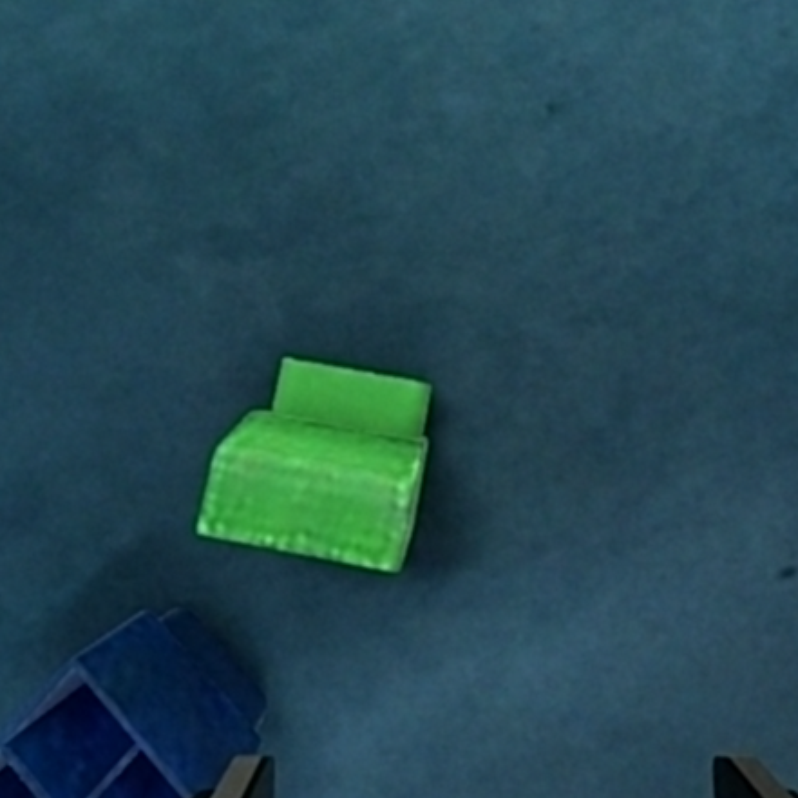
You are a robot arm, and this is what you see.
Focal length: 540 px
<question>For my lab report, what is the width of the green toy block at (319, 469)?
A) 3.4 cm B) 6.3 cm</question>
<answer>B)</answer>
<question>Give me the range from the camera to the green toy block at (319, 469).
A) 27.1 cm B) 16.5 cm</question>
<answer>B)</answer>
